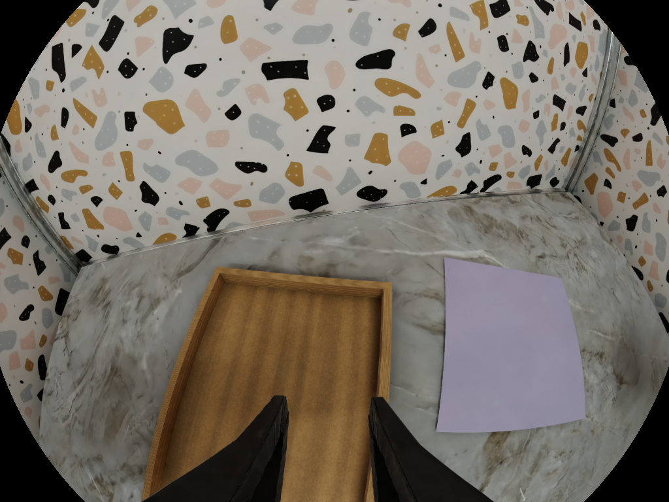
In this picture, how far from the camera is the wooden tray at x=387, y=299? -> About 218 mm.
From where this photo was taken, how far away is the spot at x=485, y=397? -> About 165 mm.
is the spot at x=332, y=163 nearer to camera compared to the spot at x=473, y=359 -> No.
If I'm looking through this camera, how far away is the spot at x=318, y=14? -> About 176 mm.
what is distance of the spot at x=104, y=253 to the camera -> About 330 mm.
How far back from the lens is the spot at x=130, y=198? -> About 278 mm.
